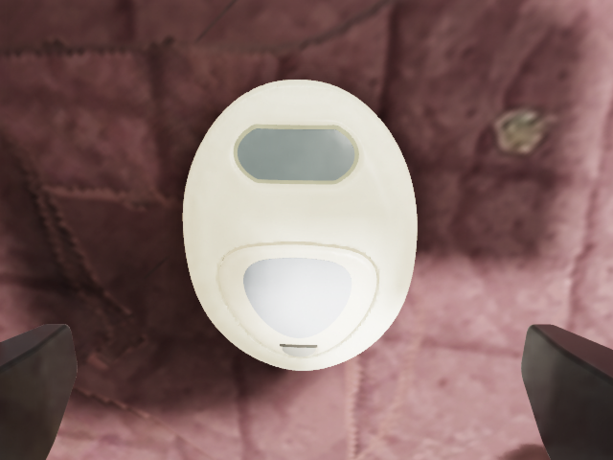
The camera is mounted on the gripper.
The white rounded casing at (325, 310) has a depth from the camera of 0.164 m.
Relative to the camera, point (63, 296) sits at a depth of 0.189 m.
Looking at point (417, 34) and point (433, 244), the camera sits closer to point (417, 34).
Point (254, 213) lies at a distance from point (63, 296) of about 0.067 m.
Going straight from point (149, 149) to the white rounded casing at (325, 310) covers 0.057 m.
